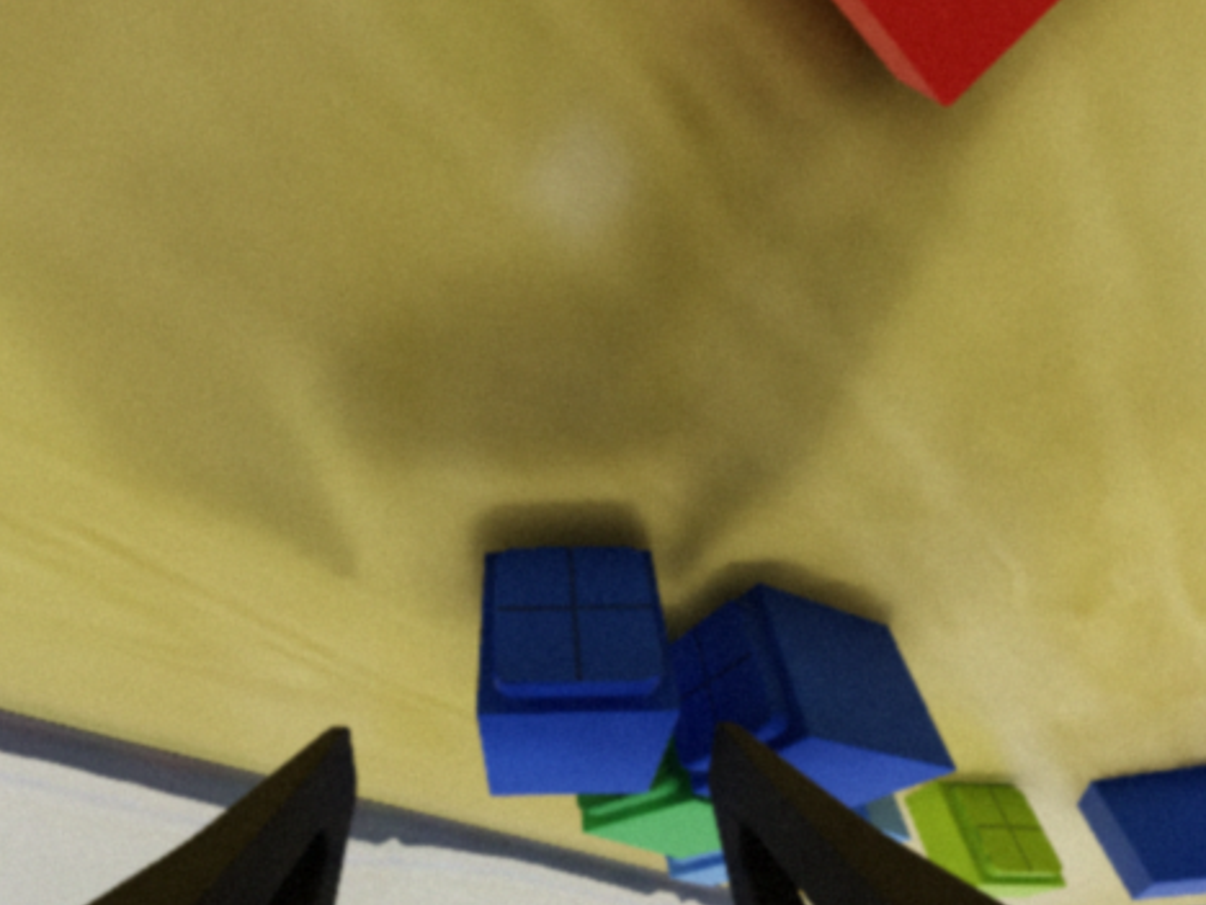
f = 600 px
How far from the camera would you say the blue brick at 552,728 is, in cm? I'd estimate 9.6 centimeters.
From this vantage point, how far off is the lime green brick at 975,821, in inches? Depth: 7.9 inches.
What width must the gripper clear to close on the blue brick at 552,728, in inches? Around 1.2 inches, I'd say.
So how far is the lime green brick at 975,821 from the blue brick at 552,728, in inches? About 7.6 inches, straight-line.
